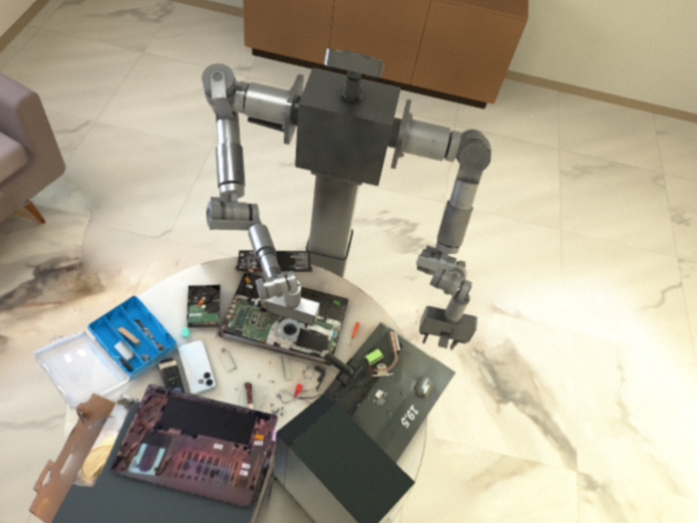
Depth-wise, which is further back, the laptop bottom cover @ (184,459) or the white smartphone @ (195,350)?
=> The white smartphone
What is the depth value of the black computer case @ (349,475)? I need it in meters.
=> 1.32 m
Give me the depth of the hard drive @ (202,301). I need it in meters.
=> 1.90 m
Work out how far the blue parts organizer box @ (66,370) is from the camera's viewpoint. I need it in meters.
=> 1.69 m
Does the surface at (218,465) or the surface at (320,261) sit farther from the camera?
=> The surface at (320,261)
